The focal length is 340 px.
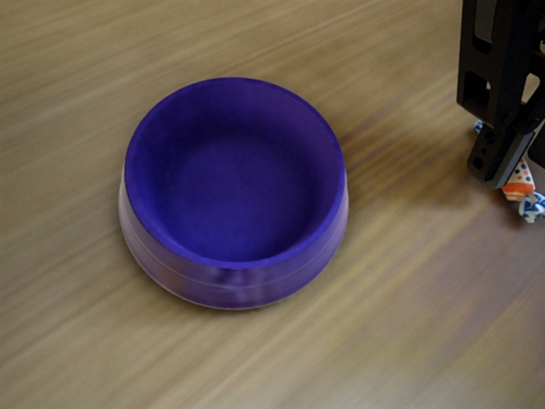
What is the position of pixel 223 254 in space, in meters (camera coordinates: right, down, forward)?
(-0.024, 0.025, 0.166)

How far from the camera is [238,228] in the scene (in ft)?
0.57

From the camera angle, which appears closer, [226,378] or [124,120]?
[226,378]

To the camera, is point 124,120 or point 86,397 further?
point 124,120

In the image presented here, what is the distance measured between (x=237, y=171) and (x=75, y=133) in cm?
9.4

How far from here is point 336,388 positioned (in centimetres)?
15.3

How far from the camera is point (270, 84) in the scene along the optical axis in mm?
170

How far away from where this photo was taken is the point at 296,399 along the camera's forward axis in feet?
0.49

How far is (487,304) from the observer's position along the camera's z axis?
0.18 m

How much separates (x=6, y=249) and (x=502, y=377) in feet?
0.81

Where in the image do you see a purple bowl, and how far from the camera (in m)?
[277, 200], 0.181 m

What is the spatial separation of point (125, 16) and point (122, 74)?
50 mm

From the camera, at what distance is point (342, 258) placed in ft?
0.58

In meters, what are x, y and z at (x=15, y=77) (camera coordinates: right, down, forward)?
(-0.152, -0.076, 0.200)

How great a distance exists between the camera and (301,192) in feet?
0.60

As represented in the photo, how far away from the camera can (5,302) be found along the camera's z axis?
15.2cm

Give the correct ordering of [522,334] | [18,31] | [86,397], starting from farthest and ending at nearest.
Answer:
1. [18,31]
2. [522,334]
3. [86,397]

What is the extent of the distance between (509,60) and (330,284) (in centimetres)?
12.0
